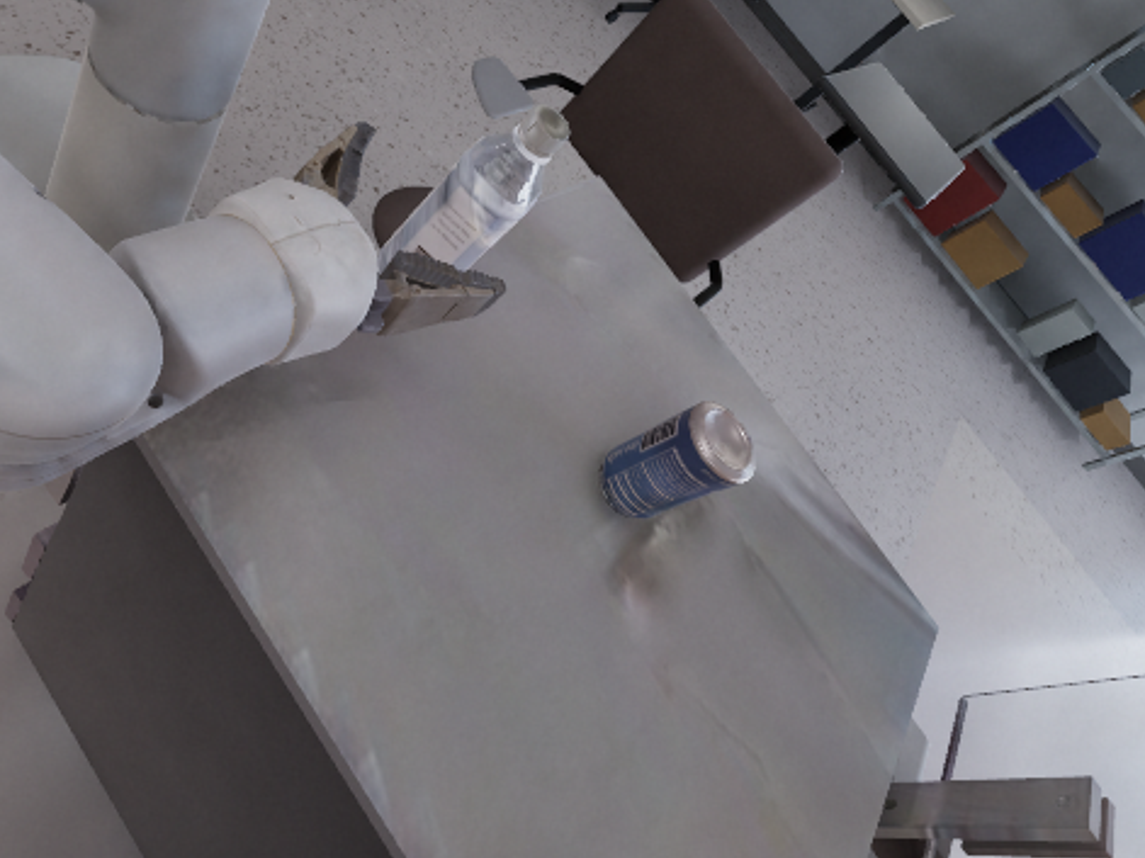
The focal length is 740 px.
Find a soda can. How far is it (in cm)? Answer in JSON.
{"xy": [713, 448], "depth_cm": 54.8}
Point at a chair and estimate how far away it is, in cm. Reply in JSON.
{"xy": [677, 105], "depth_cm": 128.0}
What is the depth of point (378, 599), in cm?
48.1
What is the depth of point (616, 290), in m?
0.782
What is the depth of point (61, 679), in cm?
91.8
